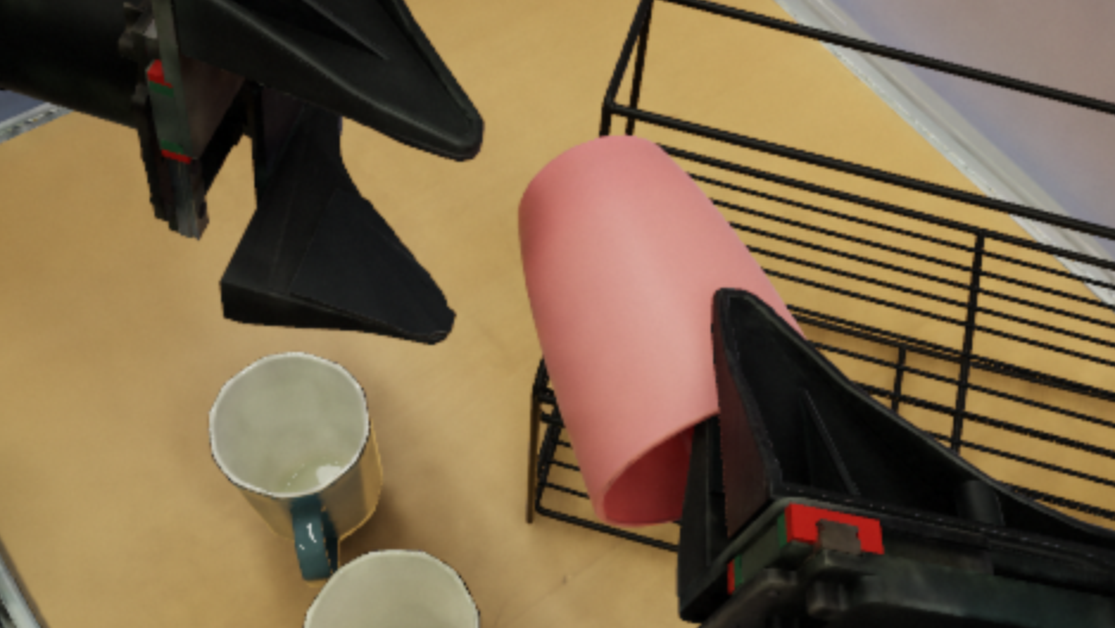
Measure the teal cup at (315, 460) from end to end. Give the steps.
Real size ~ 11.0 cm
Edge pixels: (245, 367), (363, 523)
Size in pixels = sqrt((363 - 245)**2 + (523 - 367)**2) = 196 px
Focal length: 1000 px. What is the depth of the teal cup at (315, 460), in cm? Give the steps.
Depth = focal length * real size / size in pixels = 1000 * 11.0 / 196 = 56.1 cm
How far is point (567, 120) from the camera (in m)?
0.774
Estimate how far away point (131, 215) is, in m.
0.705
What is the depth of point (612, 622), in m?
0.605
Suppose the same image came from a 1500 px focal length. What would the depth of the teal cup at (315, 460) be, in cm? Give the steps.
Depth = focal length * real size / size in pixels = 1500 * 11.0 / 196 = 84.2 cm
